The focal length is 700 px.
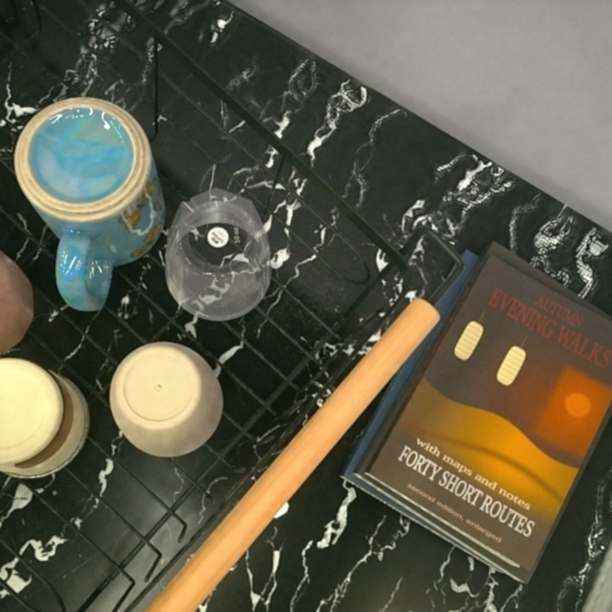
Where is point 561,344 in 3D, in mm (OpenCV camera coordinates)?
(198, 30, 541)

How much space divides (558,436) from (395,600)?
0.178 m

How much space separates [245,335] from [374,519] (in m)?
0.180

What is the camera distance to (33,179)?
0.432 metres

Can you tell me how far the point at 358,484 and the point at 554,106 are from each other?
0.344 meters

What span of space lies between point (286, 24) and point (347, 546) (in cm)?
47.0

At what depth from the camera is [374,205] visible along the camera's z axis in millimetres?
611

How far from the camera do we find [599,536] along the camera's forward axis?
0.573m

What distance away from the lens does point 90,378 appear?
0.548 meters

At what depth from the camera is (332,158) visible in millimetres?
615

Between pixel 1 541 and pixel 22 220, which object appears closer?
pixel 1 541

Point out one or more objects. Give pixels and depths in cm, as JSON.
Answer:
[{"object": "blue cup", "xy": [76, 172], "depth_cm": 44.2}, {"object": "clear cup", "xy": [201, 250], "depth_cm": 46.9}, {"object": "book", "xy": [536, 362], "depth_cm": 53.7}, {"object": "beige cup", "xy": [146, 385], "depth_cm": 42.3}, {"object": "black wire dish rack", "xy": [306, 455], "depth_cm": 35.8}]

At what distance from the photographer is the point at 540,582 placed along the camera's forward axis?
55.9 cm

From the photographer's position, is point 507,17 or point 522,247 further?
point 522,247

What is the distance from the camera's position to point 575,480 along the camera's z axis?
54.3cm

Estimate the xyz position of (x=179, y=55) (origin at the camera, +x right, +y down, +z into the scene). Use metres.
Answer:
(-0.082, -0.163, 0.453)

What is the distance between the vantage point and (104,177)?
1.452 ft

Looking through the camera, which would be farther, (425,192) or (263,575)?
(425,192)
